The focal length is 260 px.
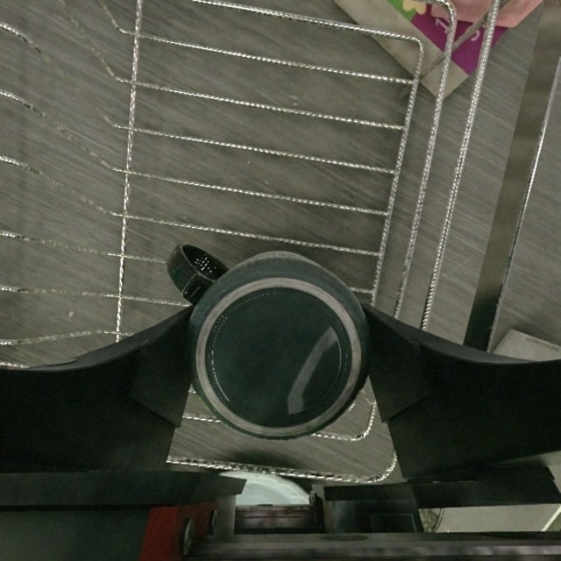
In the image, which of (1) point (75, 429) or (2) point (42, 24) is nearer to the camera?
(1) point (75, 429)

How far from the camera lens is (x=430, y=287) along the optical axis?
0.142m

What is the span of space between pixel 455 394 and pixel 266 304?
69 millimetres

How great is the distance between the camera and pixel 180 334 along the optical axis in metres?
0.114

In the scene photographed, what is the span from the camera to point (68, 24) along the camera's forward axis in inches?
7.77

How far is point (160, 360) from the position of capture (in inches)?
3.80

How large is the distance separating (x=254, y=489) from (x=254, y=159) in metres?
0.300

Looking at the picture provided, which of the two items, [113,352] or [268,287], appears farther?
[268,287]

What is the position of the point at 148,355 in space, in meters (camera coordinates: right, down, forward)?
(-0.045, 0.026, 0.088)

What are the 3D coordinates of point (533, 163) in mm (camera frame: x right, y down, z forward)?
(100, -46, 102)

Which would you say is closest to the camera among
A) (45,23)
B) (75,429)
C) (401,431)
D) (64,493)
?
(64,493)

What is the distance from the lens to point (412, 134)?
20.8 cm

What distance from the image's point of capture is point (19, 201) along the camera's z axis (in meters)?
0.214

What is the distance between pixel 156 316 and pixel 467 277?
0.276 m

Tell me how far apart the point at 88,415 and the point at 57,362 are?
0.056ft

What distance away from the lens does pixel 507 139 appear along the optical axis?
8.23 inches

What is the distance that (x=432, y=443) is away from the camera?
83 millimetres

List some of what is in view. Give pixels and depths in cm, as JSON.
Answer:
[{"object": "dark gray mug", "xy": [246, 346], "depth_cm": 11.0}, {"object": "metal dish rack", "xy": [439, 253], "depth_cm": 13.9}]
